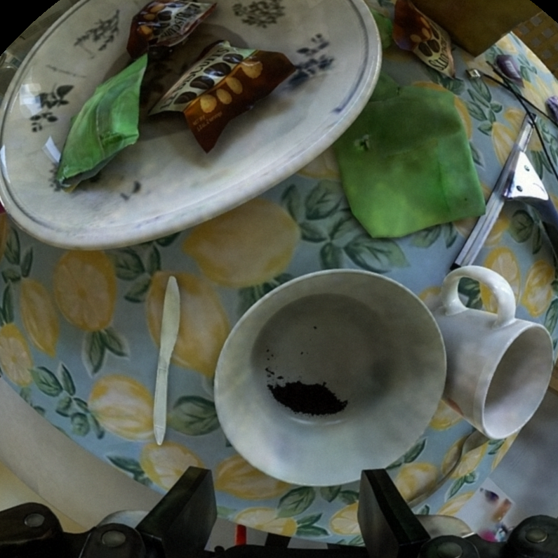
What is the distance between the camera and the white mug at pixel (505, 365)? (Unit: cm)
16.0
What's the straight distance from the green rag at pixel (409, 130) over to the white bowl at pixel (329, 313)? (Unit: cm)
16.0
The green wrapper at pixel (93, 147) — depth? (Unit: cm)
15.5
What's the extra depth of point (549, 262) beyond the green rag at pixel (409, 130)? (Unit: cm)
4.1
